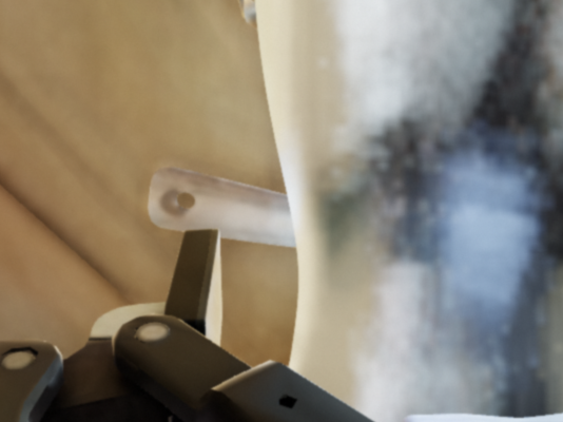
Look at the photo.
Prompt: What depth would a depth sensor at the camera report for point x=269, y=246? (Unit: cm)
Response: Approximately 20.4 cm.

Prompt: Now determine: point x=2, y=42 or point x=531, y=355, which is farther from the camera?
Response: Point x=2, y=42.

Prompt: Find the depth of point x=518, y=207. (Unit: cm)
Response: Approximately 11.1 cm.

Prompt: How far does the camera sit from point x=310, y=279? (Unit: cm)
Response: Approximately 14.7 cm.

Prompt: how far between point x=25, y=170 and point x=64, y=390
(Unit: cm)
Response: Approximately 9.4 cm.

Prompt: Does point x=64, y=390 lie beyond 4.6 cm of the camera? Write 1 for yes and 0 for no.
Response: 1

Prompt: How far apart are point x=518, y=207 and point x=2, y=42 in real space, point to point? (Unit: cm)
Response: Approximately 12.5 cm.

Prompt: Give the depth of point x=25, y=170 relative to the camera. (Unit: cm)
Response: Approximately 19.1 cm.

